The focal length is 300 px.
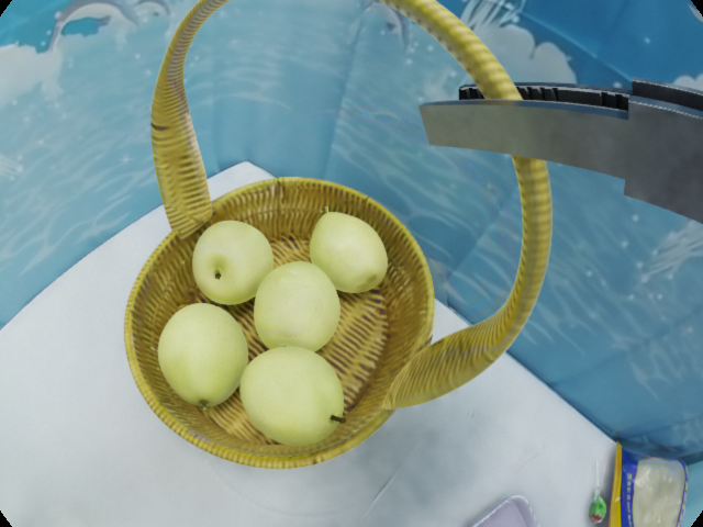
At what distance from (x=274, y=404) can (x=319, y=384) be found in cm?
3.1

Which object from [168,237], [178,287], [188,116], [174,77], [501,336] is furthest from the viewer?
[178,287]

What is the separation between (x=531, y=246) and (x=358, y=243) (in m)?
0.19

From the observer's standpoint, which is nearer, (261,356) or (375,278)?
(261,356)

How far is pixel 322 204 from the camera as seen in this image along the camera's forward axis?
32.2 cm

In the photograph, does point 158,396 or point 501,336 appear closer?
point 501,336

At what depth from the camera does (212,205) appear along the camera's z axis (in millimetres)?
257

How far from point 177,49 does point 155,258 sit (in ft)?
0.54

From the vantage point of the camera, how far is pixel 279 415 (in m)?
0.16

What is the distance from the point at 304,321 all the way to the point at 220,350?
0.215 feet

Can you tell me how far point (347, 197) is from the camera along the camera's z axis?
12.12 inches

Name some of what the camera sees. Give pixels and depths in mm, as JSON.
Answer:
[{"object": "pale yellow pear", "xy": [222, 269], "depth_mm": 227}]

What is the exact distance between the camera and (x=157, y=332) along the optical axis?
0.21 meters

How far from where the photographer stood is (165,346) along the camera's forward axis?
177 millimetres

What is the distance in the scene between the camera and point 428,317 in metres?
0.23

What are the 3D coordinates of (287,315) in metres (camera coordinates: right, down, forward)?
(-0.047, 0.038, 0.211)

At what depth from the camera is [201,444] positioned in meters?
0.14

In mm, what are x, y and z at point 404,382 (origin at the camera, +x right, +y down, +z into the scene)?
(33, 75, 173)
